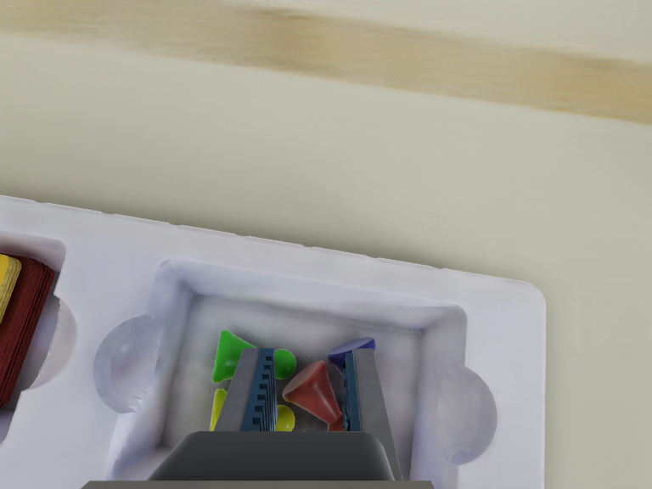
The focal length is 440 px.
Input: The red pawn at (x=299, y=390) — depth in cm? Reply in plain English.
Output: About 13.3cm.
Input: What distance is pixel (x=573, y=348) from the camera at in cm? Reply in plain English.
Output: Close to 16.2cm.
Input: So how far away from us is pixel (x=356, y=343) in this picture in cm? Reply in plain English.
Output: 14.6cm from the camera.
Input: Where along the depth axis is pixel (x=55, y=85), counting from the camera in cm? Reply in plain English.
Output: Maybe 17.6cm.
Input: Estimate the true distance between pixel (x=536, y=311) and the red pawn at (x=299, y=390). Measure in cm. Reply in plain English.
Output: approx 7.6cm
